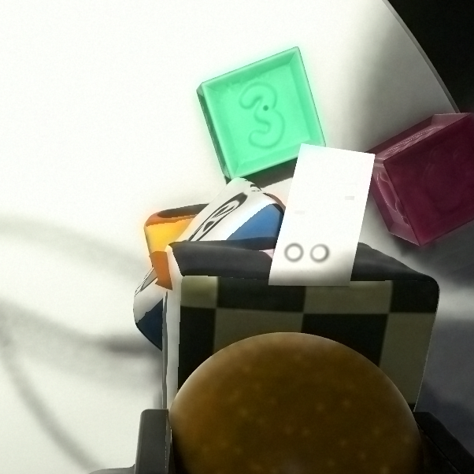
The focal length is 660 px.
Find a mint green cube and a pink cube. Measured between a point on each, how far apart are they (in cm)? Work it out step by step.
Mint green cube: pixel (264, 98), depth ≈ 35.0 cm
Pink cube: pixel (442, 168), depth ≈ 35.8 cm
Gap across the image ≈ 10.4 cm
Depth gap = 35.8 - 35.0 = 0.8 cm
Straight-line distance = √(gap across the image² + depth gap²) = √(10.4² + 0.8²) = 10.4 cm
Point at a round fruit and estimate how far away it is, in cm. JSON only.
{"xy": [282, 412], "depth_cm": 13.4}
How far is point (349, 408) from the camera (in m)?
0.135
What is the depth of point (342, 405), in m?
0.135
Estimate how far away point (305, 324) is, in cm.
19.0
